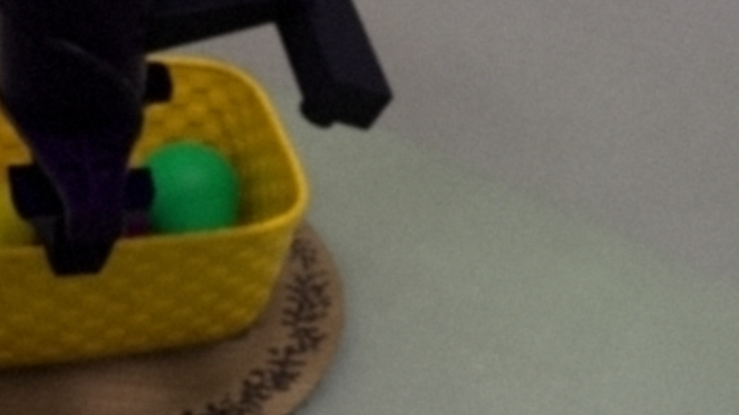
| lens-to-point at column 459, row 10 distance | 85.4 cm |
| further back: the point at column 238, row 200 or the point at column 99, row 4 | The point at column 238, row 200 |
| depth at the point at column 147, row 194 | 49.5 cm |
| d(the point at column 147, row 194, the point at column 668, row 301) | 44.8 cm |
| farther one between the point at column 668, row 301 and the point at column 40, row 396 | The point at column 668, row 301 |
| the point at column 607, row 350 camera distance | 75.9 cm |
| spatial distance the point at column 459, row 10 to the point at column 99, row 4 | 45.3 cm |
